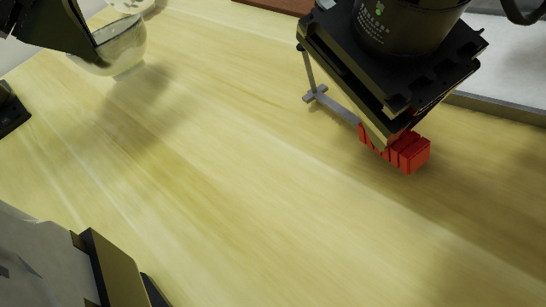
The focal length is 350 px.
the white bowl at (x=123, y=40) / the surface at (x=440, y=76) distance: 0.386 m
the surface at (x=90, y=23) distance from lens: 0.773 m
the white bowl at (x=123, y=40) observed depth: 0.442 m
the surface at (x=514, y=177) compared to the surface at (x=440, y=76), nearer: the surface at (x=440, y=76)
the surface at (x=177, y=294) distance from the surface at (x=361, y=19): 0.260 m
